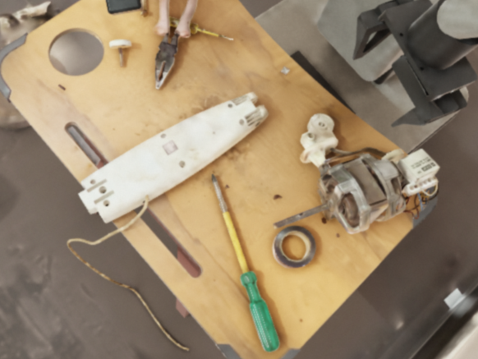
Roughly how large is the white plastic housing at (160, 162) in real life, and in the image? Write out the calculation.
Physical span ≈ 26.5 cm
Edges: (86, 207), (254, 106)
Apparent span = √((254 - 86)² + (207 - 106)²) = 196 px
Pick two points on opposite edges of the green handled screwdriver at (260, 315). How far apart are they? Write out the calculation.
Physical span ≈ 10.3 cm
Edges: (246, 272), (273, 351)
Apparent span = √((273 - 246)² + (351 - 272)²) = 83 px
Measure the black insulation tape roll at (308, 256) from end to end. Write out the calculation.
Physical span ≈ 6.0 cm
Edges: (278, 263), (309, 232)
Apparent span = √((309 - 278)² + (263 - 232)²) = 44 px
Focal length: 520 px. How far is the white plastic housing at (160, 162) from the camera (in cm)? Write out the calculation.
Depth = focal length × physical span / apparent span = 520 × 26.5 / 196 = 70.3 cm
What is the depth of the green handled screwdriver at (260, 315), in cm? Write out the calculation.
Depth = focal length × physical span / apparent span = 520 × 10.3 / 83 = 64.5 cm
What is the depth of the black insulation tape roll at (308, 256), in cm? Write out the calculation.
Depth = focal length × physical span / apparent span = 520 × 6.0 / 44 = 70.9 cm
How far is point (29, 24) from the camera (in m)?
1.365
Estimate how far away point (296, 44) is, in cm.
121.2
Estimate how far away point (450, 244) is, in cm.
129.0
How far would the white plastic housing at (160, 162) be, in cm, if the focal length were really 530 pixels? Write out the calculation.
Depth = focal length × physical span / apparent span = 530 × 26.5 / 196 = 71.7 cm
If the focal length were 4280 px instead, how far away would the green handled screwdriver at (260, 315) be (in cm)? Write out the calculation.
Depth = focal length × physical span / apparent span = 4280 × 10.3 / 83 = 531.1 cm
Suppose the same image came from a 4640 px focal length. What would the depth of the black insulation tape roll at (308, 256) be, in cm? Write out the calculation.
Depth = focal length × physical span / apparent span = 4640 × 6.0 / 44 = 632.7 cm
